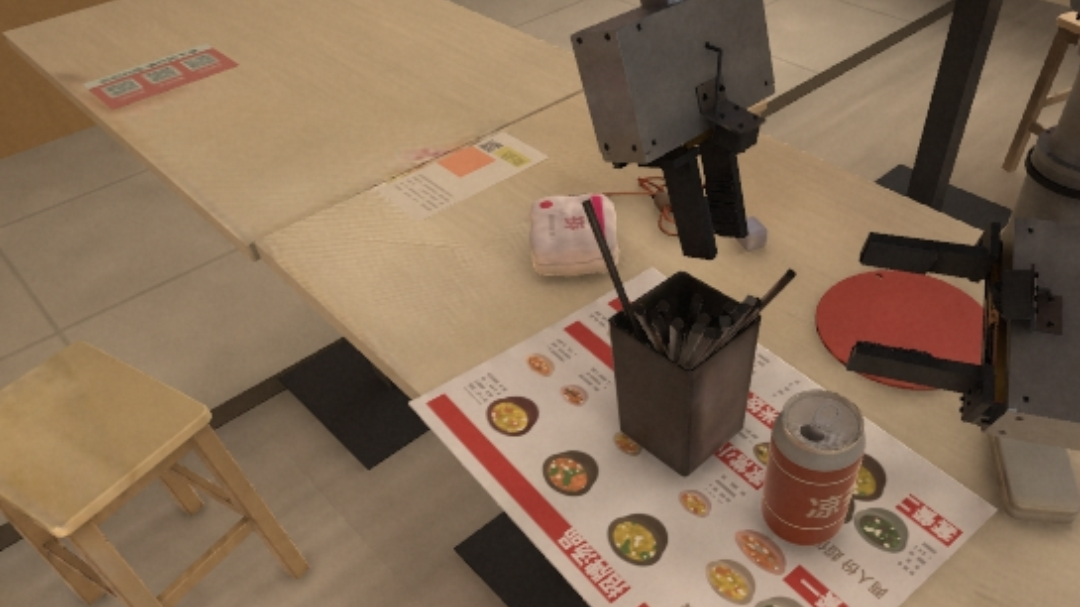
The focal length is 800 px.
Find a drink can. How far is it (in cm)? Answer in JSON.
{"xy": [829, 447], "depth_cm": 54.1}
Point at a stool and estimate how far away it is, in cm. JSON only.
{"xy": [78, 451], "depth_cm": 111.2}
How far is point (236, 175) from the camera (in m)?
1.028
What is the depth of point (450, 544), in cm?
151.1
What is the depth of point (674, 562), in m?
0.617
